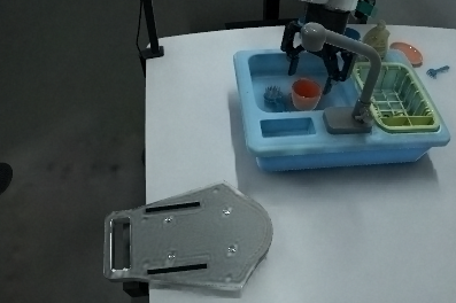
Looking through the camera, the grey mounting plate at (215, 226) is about 57.5 centimetres away.
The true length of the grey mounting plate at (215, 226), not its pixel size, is 27.7 centimetres.
